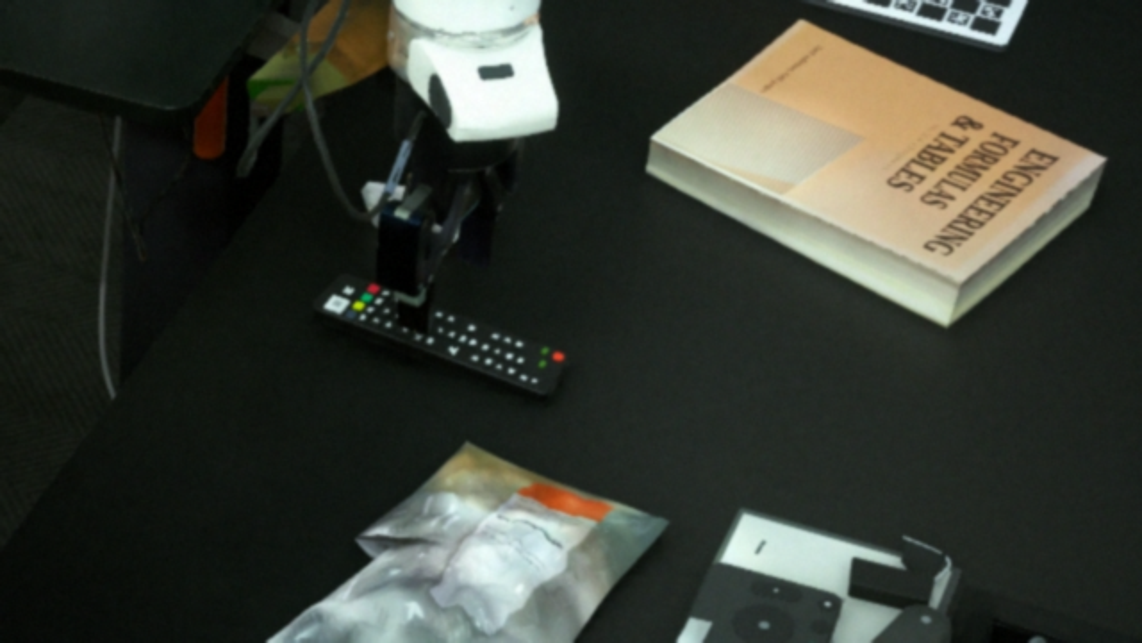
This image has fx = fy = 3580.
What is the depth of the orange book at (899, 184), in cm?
243.2
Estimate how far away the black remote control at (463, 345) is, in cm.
233.9
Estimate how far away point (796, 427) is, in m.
2.218
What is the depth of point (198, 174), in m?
2.659
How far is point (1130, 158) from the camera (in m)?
2.478
